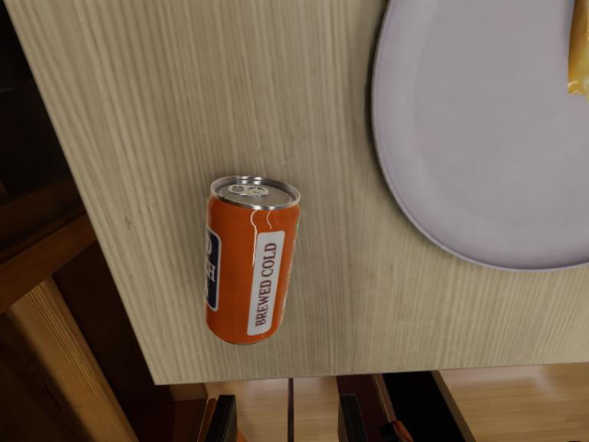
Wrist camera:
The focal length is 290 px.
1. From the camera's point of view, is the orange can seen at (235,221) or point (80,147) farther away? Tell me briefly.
Point (80,147) is more distant.
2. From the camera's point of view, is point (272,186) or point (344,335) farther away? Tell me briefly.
Point (344,335) is more distant.
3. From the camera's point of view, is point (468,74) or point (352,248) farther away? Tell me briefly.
Point (352,248) is more distant.
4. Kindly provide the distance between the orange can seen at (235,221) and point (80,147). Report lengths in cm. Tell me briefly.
Just about 12.8 centimetres.
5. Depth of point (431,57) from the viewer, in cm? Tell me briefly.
Close to 17.4 centimetres.
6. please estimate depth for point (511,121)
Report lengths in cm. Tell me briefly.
It's 18.7 centimetres away.
